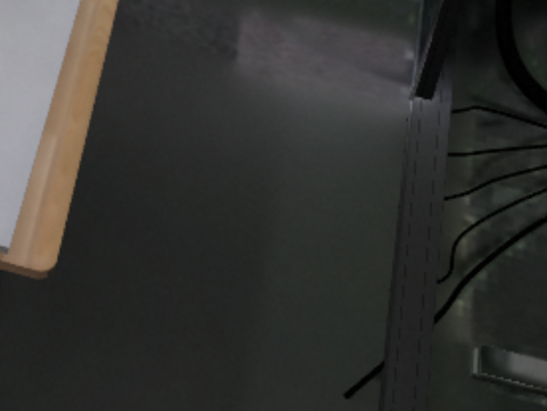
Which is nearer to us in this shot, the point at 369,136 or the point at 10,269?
the point at 10,269
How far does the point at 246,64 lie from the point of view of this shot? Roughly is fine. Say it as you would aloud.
three hundred twenty-two centimetres
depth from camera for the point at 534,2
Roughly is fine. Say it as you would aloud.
three hundred fifty-three centimetres
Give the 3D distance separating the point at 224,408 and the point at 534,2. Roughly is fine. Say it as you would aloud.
one hundred twenty-nine centimetres
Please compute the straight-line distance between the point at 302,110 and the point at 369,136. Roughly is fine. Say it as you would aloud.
fifteen centimetres
